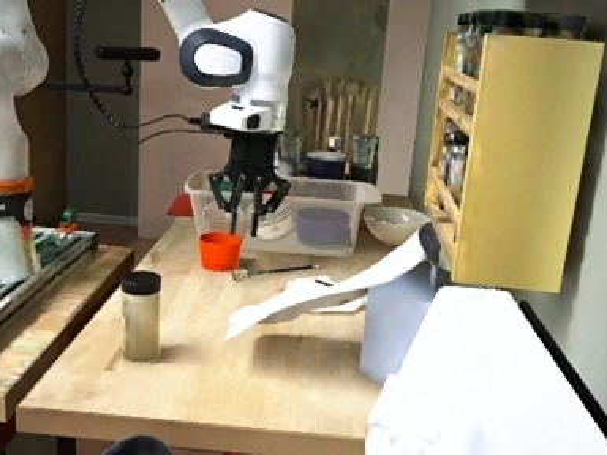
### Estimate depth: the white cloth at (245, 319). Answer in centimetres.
90.1

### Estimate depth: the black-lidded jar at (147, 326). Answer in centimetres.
89.4

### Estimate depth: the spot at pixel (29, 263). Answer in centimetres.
117.3

